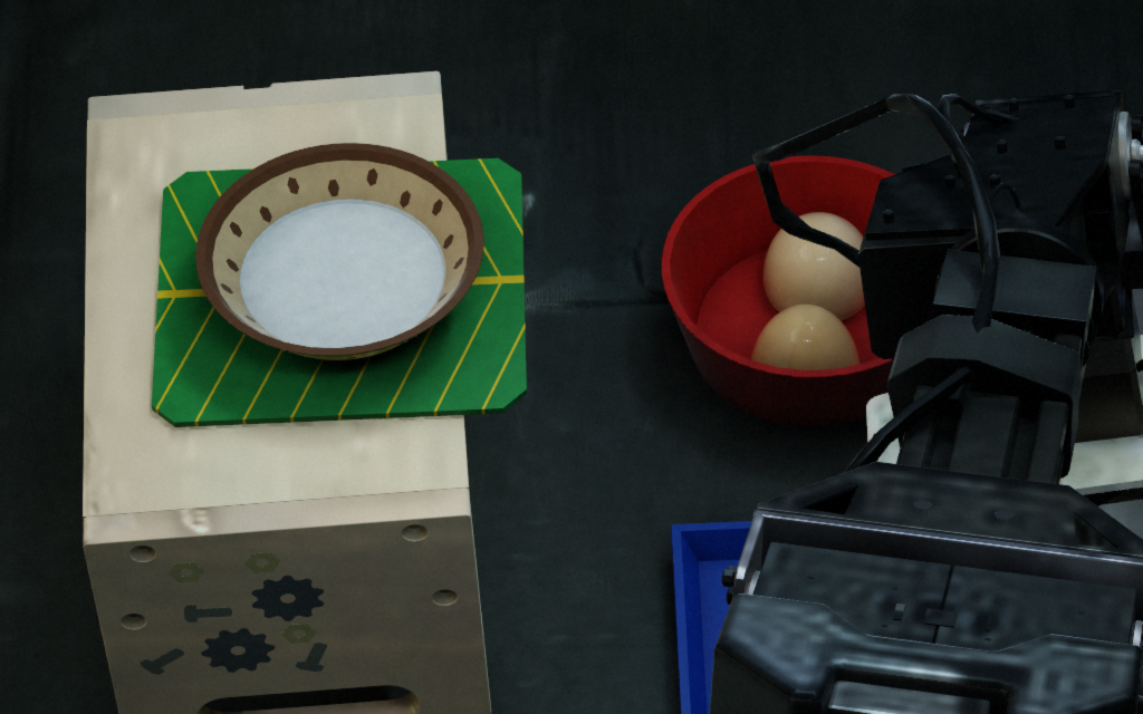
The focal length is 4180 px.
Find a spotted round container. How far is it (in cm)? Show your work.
Location: (322, 269)
Edge pixels: (195, 251), (483, 251)
Size in the image = 483 - 195 = 288 px
Actual size ~ 9.7 cm
Distance from the camera = focal length * actual size / size in the image = 4180 * 9.7 / 288 = 140.8 cm
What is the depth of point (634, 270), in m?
1.613
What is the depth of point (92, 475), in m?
1.389
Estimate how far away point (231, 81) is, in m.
1.689
